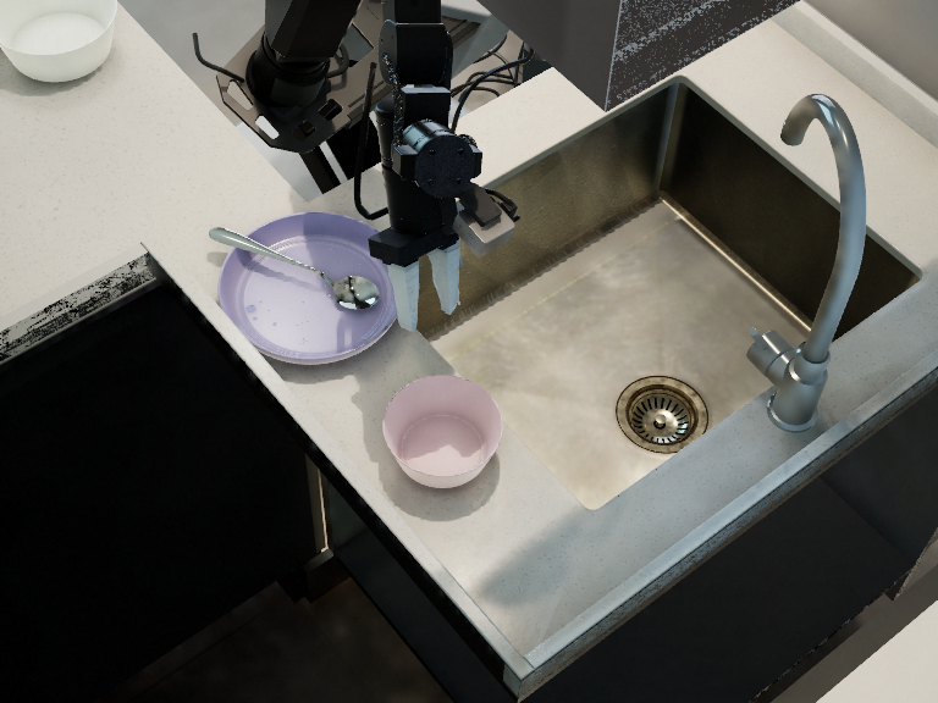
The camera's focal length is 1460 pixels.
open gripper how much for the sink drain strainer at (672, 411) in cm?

Roughly 8cm.

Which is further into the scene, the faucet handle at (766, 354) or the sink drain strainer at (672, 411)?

It's the sink drain strainer.

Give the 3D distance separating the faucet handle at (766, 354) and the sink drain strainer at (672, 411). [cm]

Straight line: 32cm.

